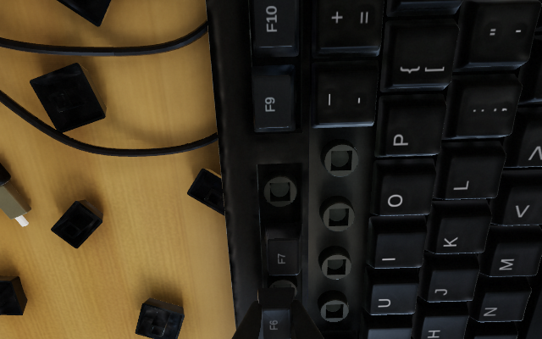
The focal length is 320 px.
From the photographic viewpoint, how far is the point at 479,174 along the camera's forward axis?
9.1cm

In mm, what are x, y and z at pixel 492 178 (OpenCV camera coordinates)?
(64, 3, 91)

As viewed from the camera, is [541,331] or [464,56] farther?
[541,331]

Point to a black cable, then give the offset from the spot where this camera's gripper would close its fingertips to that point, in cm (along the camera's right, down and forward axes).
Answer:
(79,52), offset (-6.0, -8.3, -0.8)

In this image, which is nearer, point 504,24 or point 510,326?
point 504,24

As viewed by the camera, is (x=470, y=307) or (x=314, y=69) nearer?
(x=314, y=69)

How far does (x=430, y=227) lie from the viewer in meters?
0.101

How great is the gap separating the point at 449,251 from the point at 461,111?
0.044 m

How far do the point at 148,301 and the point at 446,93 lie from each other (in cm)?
13.4

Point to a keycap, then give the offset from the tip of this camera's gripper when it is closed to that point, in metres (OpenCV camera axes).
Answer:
(153, 312), offset (-0.053, 0.014, 0.034)

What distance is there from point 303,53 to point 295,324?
71mm

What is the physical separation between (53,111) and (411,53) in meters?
0.110

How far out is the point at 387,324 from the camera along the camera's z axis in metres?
0.111

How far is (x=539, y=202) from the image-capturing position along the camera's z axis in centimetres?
9.4

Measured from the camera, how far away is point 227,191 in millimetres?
96

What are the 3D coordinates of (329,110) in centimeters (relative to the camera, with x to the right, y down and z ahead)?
(1.5, -1.6, 8.4)

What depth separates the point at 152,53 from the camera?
0.100 meters

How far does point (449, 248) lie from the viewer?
0.325ft

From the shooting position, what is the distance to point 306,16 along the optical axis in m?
0.079
